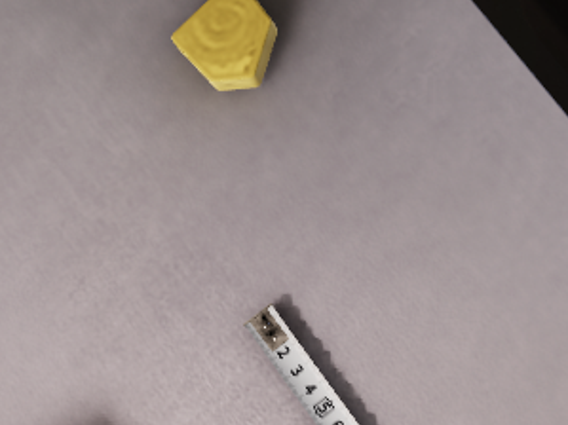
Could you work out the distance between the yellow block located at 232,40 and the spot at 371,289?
12.7 cm
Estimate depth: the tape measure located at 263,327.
96.2 cm
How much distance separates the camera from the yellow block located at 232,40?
97.9 cm
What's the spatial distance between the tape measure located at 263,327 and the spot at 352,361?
4.2 cm
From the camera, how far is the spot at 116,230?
98.9 cm
